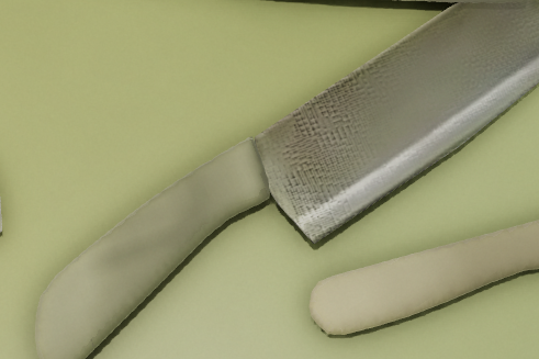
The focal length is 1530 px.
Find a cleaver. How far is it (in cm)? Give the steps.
Position in the image: (507, 56)
Edge pixels: (268, 127), (334, 230)
Apparent size = √((334 - 268)² + (230 - 127)²) = 122 px
True size ≈ 5.2 cm
Distance = focal length × true size / apparent size = 1530 × 5.2 / 122 = 65.2 cm
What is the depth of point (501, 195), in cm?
64.2
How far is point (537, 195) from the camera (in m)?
0.642
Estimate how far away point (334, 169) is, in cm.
63.8
